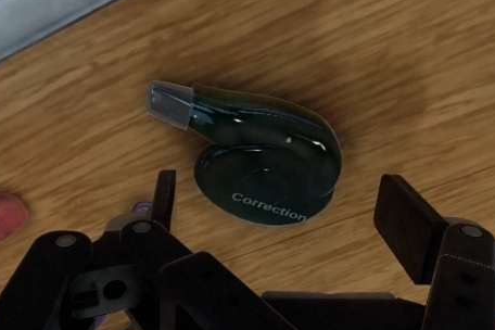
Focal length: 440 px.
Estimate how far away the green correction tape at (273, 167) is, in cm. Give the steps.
Actual size ≈ 5.1 cm
Opposite edges: (230, 214), (250, 93)
Apparent size = sqrt((250 - 230)^2 + (214 - 93)^2) = 123 px
Distance from the camera = focal length * actual size / apparent size = 440 * 5.1 / 123 = 18.2 cm
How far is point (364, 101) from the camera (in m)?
0.178
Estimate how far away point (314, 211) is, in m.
0.183
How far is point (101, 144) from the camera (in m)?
0.186
